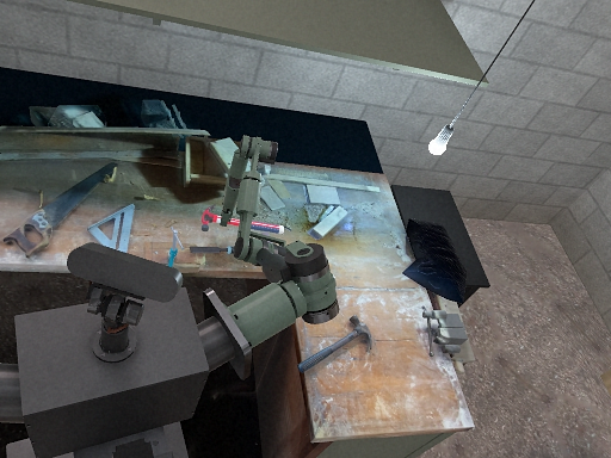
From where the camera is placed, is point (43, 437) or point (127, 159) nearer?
point (43, 437)

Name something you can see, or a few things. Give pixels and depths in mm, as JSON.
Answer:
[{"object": "long white strip", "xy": [345, 185], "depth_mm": 2174}, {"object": "metal bench vise", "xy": [448, 322], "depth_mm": 1823}, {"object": "hand saw", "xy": [49, 220], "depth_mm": 1649}, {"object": "pale rectangular block", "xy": [329, 220], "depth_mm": 2007}, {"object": "black bag", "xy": [445, 271], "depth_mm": 2013}, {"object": "grey batten", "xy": [5, 158], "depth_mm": 1739}]

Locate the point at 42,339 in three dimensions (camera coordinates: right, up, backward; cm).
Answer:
(-40.7, -17.1, -79.2)

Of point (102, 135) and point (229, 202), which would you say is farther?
point (102, 135)

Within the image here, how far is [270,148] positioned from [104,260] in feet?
2.750

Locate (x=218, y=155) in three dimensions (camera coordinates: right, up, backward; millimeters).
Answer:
(-324, 275, -1914)

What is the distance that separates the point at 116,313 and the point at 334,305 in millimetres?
487

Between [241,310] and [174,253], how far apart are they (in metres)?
0.728

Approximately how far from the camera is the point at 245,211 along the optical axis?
1417 millimetres

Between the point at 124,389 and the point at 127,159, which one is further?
the point at 127,159

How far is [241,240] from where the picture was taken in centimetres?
139.3

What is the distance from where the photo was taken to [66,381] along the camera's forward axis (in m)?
0.764

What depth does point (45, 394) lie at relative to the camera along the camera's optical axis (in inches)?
29.34

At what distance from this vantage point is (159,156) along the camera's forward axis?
195.0cm

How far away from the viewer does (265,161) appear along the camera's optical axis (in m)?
1.489

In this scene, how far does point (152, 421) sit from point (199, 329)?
185mm

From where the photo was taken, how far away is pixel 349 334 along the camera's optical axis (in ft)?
5.586

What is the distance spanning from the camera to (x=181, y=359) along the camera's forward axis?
0.838 meters
